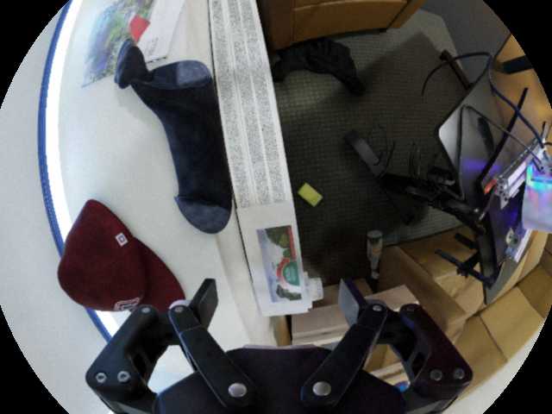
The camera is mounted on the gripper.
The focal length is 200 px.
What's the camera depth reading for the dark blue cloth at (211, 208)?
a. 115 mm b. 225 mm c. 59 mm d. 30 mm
b. 225 mm
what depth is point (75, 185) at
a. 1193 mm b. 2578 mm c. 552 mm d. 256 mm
d. 256 mm
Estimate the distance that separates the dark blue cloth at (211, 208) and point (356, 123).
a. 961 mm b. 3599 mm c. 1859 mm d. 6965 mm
a. 961 mm
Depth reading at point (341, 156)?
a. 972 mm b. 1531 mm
a. 972 mm
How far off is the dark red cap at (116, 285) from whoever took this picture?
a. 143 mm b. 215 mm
b. 215 mm
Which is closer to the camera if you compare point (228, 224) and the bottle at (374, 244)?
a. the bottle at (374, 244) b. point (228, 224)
b. point (228, 224)
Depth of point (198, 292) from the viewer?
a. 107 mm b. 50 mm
a. 107 mm
